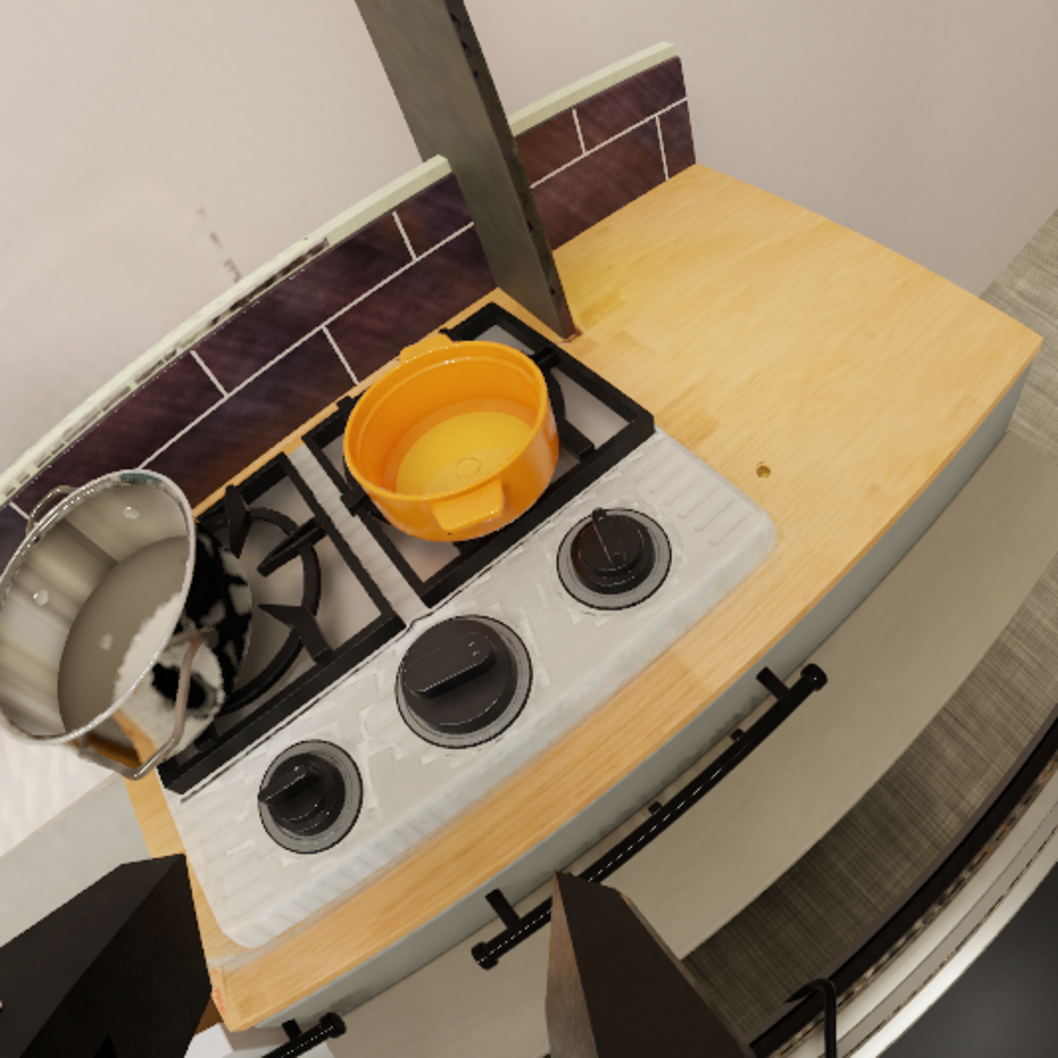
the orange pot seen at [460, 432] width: 9.2 cm
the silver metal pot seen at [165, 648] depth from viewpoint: 25.9 cm
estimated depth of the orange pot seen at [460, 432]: 34.2 cm
